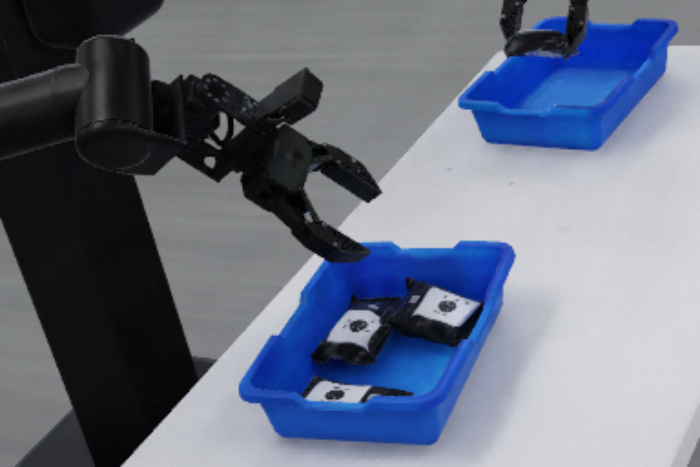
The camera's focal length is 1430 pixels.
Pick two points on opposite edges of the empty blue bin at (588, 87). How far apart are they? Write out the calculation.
Physical span ≈ 31.8 cm
Opposite edges: (481, 136), (667, 51)
Span in the image = sqrt((667 - 481)^2 + (136 - 51)^2) = 205 px
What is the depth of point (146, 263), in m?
2.24
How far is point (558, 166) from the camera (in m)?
2.01
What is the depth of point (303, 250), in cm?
354.1
